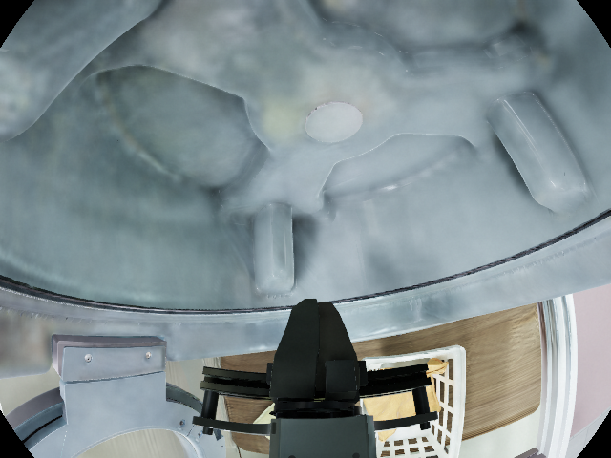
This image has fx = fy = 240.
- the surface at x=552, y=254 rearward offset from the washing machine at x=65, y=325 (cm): 2.4
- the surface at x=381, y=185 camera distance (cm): 19.5
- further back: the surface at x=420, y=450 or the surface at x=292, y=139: surface at x=420, y=450
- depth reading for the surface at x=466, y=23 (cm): 6.1
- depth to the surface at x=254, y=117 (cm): 9.5
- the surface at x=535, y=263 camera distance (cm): 10.3
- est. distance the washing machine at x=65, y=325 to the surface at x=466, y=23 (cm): 21.6
